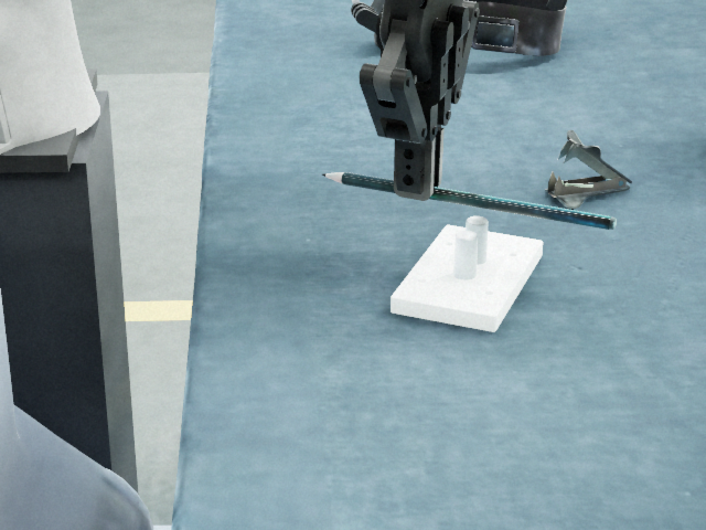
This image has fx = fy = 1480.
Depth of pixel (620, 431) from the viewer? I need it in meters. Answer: about 0.706m
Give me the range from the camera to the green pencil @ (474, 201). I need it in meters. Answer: about 0.826m
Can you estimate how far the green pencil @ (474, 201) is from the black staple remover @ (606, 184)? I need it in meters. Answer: about 0.155m
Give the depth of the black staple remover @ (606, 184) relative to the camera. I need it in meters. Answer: about 0.948m
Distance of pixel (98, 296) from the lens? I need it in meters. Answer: about 1.053m
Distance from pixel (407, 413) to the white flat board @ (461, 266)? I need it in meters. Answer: about 0.128m
